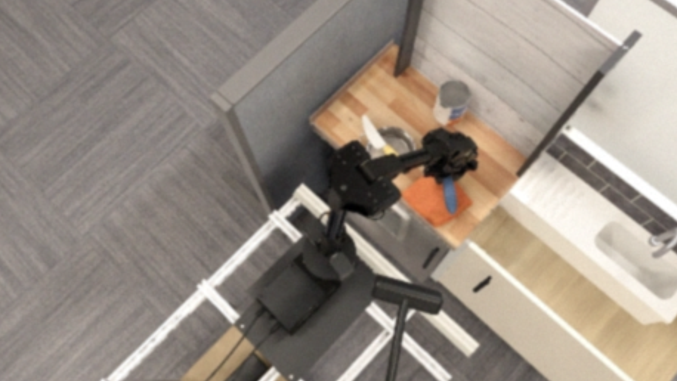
Q1. camera-to-cupboard door at [513, 310] minus camera-to-toy knife at [370, 129]?
[A] 10cm [B] 19cm
A1. [B]

Q2. Which is the more distant of the spot at [194, 12] and the fork at [453, 200]?
[A] the fork at [453, 200] [B] the spot at [194, 12]
A2. [B]

Q3. is the camera less than 200cm away from the spot at [526, 325]
[A] Yes [B] No
A3. [A]

Q4. So which is further, the spot at [318, 343] or the spot at [195, 152]?
[A] the spot at [195, 152] [B] the spot at [318, 343]
A4. [A]

Q5. the depth at the spot at [479, 297]?
[A] 91cm [B] 241cm [C] 148cm [D] 393cm
A5. [C]

